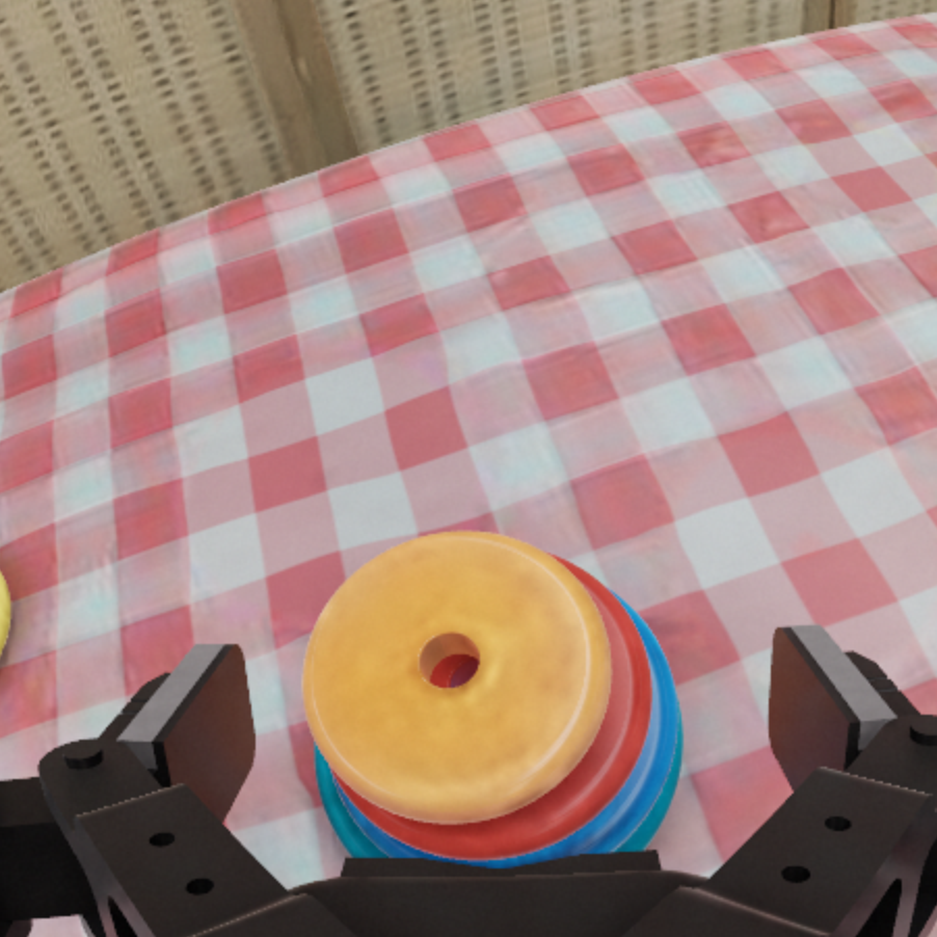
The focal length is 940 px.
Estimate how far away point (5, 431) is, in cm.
41.0
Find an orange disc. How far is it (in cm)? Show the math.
Pixel: (397, 643)
Endpoints: (301, 678), (610, 678)
Apparent size = 610 - 301 = 309 px
True size ~ 8.5 cm
Distance from the camera = focal length * true size / apparent size = 940 * 8.5 / 309 = 25.9 cm
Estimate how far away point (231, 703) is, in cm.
13.8
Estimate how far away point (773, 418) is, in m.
0.361
